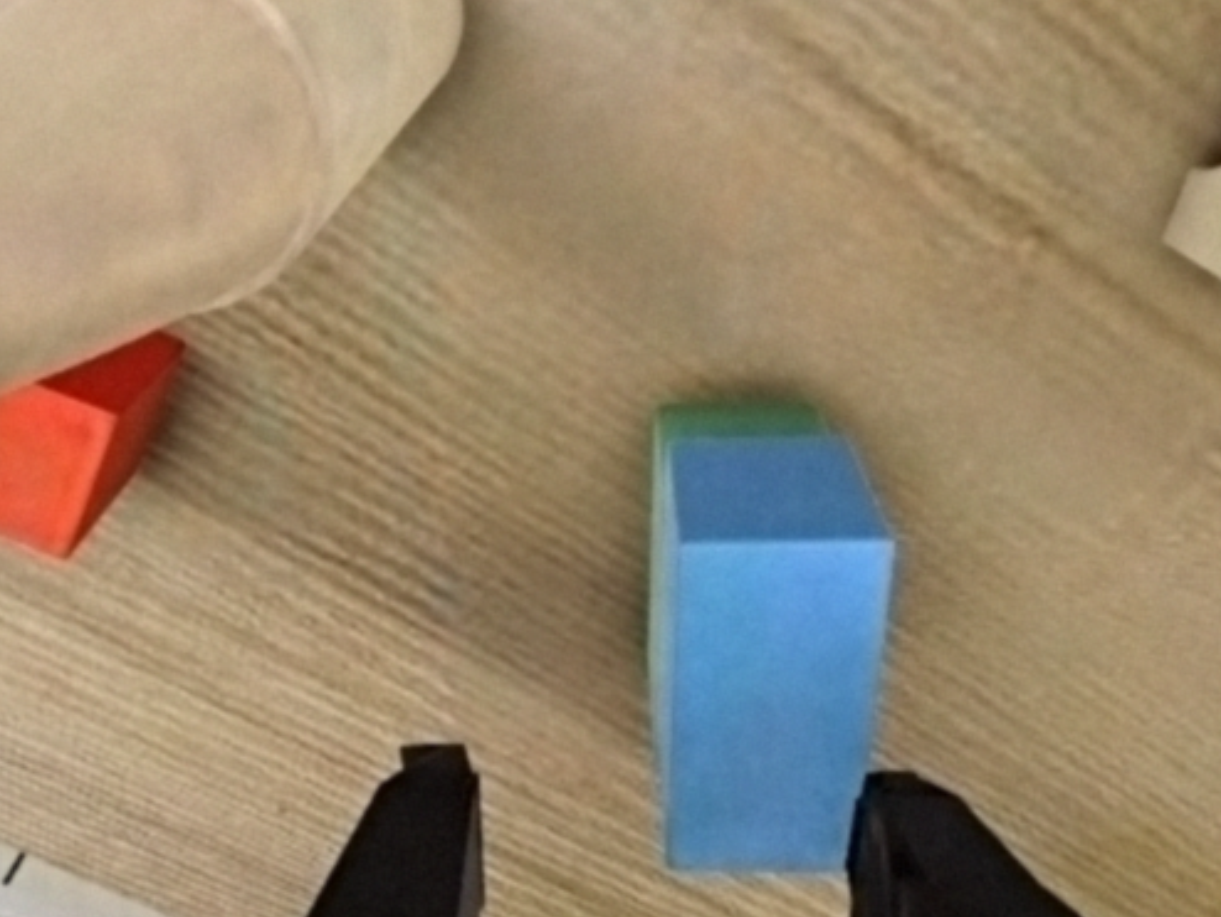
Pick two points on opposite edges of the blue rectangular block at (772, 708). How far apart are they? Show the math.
True size ≈ 6.4 cm
Edges: (767, 872), (782, 437)
Size in pixels = √((782 − 767)² + (872 − 437)²) = 435 px
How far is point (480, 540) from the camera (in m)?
0.203
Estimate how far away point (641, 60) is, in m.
0.164
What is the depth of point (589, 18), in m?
0.161
